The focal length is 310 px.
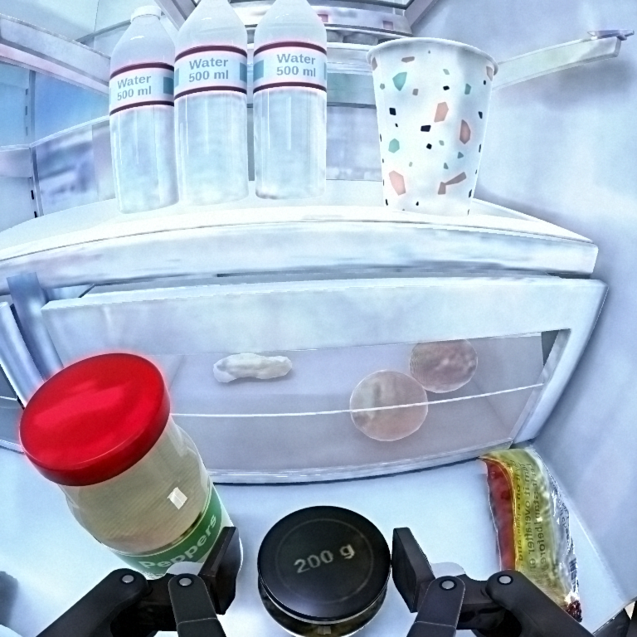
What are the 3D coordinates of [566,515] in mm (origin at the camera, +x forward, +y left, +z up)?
(140, -174, -139)

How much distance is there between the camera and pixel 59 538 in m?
0.149

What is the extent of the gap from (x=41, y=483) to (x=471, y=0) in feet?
2.409

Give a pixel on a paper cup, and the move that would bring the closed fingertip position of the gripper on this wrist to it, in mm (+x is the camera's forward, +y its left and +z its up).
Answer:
(438, 119), offset (28, -69, 213)

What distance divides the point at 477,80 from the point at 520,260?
11.6cm

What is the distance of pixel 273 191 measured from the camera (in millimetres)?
234

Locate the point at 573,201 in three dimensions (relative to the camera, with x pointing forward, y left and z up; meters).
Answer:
(0.186, -0.211, 0.097)

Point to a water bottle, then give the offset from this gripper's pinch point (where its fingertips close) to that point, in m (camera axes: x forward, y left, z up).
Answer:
(216,133), offset (0.084, 0.077, 0.239)

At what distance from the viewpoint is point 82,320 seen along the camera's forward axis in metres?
0.144

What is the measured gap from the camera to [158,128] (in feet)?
0.674

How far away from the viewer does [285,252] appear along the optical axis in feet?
0.512

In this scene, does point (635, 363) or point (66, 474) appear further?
point (635, 363)

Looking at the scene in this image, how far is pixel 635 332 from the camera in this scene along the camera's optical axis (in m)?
0.137

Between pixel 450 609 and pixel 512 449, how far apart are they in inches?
7.32

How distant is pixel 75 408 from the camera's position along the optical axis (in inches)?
3.44

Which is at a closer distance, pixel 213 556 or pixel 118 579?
pixel 118 579

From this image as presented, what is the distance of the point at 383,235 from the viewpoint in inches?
6.13

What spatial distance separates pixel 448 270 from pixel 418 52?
0.311 meters

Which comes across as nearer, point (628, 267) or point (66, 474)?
point (66, 474)
